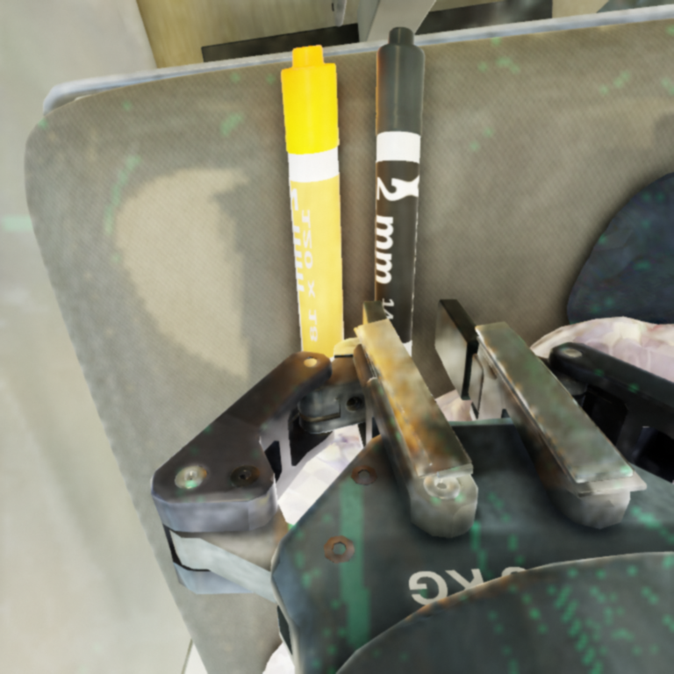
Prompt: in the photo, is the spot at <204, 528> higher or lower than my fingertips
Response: In the photo, the spot at <204, 528> appears lower than the fingertips.

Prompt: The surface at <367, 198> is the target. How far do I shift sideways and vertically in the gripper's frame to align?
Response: Move 0.017 meters left and 0.045 meters up.

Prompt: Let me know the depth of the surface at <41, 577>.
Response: Somewhere near 0.307 meters.

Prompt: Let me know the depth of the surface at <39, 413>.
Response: Somewhere near 0.337 meters.

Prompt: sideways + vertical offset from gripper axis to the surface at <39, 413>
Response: Shift 0.256 meters left and 0.134 meters down.

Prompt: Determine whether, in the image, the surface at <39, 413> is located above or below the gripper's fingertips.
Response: In the image, the surface at <39, 413> is below the gripper's fingertips.

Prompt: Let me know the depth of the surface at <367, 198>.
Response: Somewhere near 0.165 meters.

